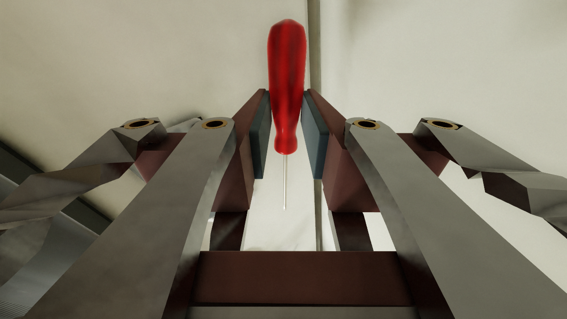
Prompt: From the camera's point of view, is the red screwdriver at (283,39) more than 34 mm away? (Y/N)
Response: Y

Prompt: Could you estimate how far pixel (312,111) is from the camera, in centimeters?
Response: From the viewpoint of this photo, pixel (312,111) is 6.7 cm away.

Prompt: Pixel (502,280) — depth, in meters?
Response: The camera is separated from pixel (502,280) by 0.013 m.

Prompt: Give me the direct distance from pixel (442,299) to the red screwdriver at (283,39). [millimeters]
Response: Pixel (442,299) and the red screwdriver at (283,39) are 90 mm apart.

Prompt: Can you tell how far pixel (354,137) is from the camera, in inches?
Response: From where the picture was taken, pixel (354,137) is about 1.4 in away.

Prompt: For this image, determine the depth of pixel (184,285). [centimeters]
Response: Along the camera's viewing axis, pixel (184,285) is 1.5 cm out.

